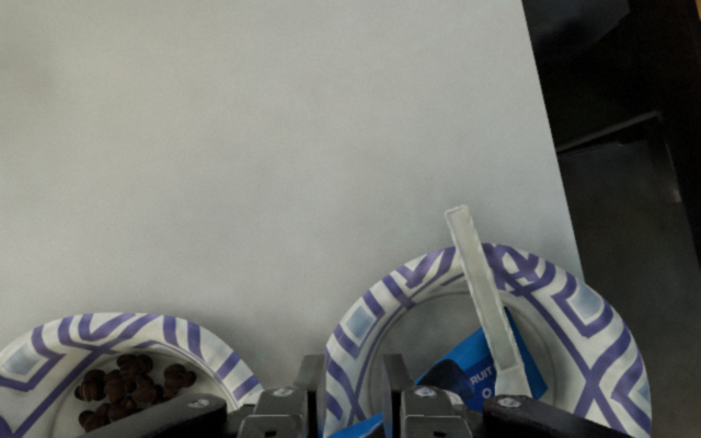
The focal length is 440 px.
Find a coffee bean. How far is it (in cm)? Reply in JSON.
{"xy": [140, 365], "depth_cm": 21.4}
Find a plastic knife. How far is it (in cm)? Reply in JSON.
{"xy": [497, 336], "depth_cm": 19.8}
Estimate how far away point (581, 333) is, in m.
0.206
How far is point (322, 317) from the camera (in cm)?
22.8
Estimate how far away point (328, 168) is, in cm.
23.0
